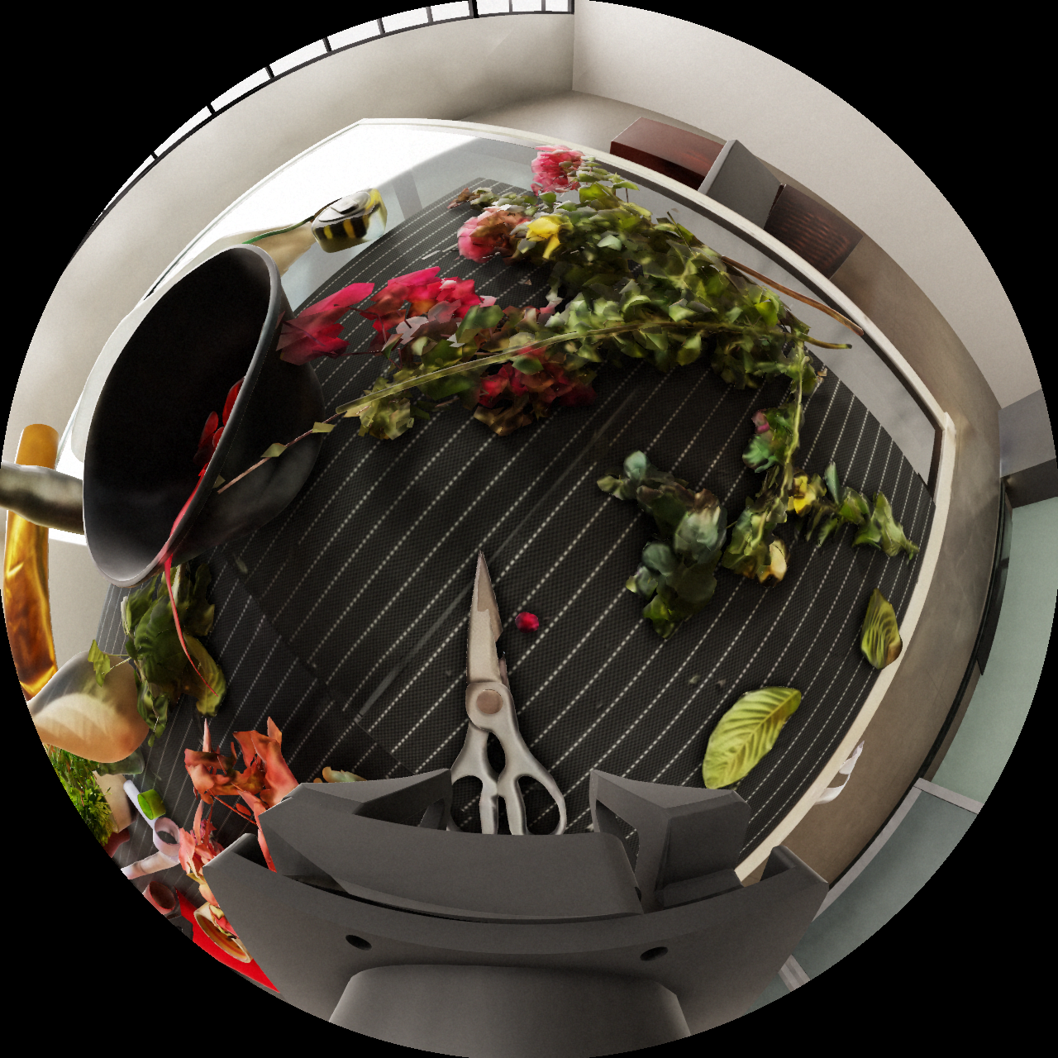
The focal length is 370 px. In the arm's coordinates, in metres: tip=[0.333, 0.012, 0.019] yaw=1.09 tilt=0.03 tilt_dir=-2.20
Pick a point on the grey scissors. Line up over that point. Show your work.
Grey scissors: at (487, 628)
Where the gripper would land: (527, 719)
Gap right in the image ≈ -0.022 m
Gap up in the image ≈ 0.056 m
Image right, in the arm's axes = (cos(yaw), sin(yaw)) = (cos(1.09), sin(1.09)) = (0.462, 0.887)
Image up, in the arm's axes = (-sin(yaw), cos(yaw)) = (-0.887, 0.462)
Move = gap right · image right + gap up · image up = -0.022 · (0.462, 0.887) + 0.056 · (-0.887, 0.462) = (-0.060, 0.006) m
Target = tip + move = (0.333, 0.012) + (-0.060, 0.006) = (0.273, 0.018) m
Distance to move = √((-0.060)² + 0.006²) = 0.060 m
Lined up to begin with (within 0.02 m)? 0.060 ≥ 0.02, so no
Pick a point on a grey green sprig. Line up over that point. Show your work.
Grey green sprig: at (699, 514)
Where the gripper would land: (527, 719)
Gap right in the image ≈ 0.090 m
Gap up in the image ≈ 0.113 m
Image right, in the arm's axes = (cos(yaw), sin(yaw)) = (cos(1.09), sin(1.09)) = (0.462, 0.887)
Image up, in the arm's axes = (-sin(yaw), cos(yaw)) = (-0.887, 0.462)
Move = gap right · image right + gap up · image up = 0.090 · (0.462, 0.887) + 0.113 · (-0.887, 0.462) = (-0.059, 0.132) m
Target = tip + move = (0.333, 0.012) + (-0.059, 0.132) = (0.274, 0.144) m
Distance to move = √((-0.059)² + 0.132²) = 0.145 m
Lined up to begin with (within 0.02 m)? 0.145 ≥ 0.02, so no
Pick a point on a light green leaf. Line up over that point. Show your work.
Light green leaf: at (756, 728)
Where the gripper would land: (527, 719)
Gap right in the image ≈ 0.152 m
Gap up in the image ≈ -0.022 m
Image right, in the arm's axes = (cos(yaw), sin(yaw)) = (cos(1.09), sin(1.09)) = (0.462, 0.887)
Image up, in the arm's axes = (-sin(yaw), cos(yaw)) = (-0.887, 0.462)
Move = gap right · image right + gap up · image up = 0.152 · (0.462, 0.887) + (-0.022) · (-0.887, 0.462) = (0.090, 0.125) m
Target = tip + move = (0.333, 0.012) + (0.090, 0.125) = (0.423, 0.137) m
Distance to move = √(0.090² + 0.125²) = 0.154 m
Lined up to begin with (within 0.02 m)? 0.154 ≥ 0.02, so no
